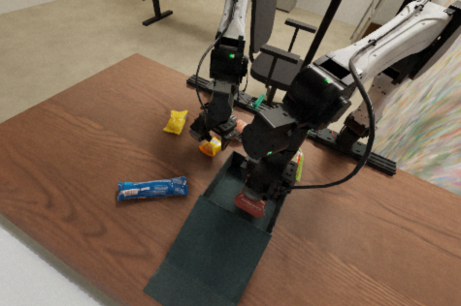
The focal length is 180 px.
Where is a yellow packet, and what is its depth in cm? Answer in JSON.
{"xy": [177, 122], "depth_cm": 66.7}
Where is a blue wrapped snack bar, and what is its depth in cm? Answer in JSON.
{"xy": [156, 191], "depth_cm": 50.8}
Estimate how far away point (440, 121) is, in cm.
109.3
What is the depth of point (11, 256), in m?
0.369
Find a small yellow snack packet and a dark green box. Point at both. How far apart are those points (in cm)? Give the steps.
Small yellow snack packet: at (211, 145), depth ~ 61.9 cm
Dark green box: at (197, 289), depth ~ 42.3 cm
Gap across the image ~ 36.5 cm
Depth gap = 61.9 - 42.3 = 19.6 cm
Distance = sqrt(gap across the image**2 + depth gap**2) = sqrt(36.5**2 + 19.6**2) = 41.4 cm
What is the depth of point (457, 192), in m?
0.798
